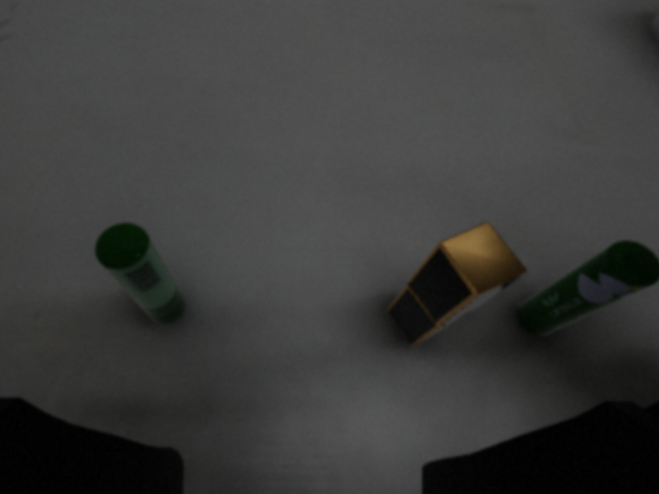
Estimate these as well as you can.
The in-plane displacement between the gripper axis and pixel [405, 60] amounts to 3.3 in to the right and 6.4 in up.
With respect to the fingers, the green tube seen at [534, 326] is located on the right.
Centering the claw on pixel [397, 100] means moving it 2.8 in to the right and 5.0 in up.
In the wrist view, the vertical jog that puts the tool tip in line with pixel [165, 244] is 1.2 in up.
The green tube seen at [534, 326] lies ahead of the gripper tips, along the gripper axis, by 4.2 in.
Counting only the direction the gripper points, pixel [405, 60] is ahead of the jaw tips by 9.3 in.
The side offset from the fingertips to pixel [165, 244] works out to 3.0 in to the left.
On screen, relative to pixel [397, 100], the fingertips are lower.
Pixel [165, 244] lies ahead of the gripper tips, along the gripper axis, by 5.3 in.
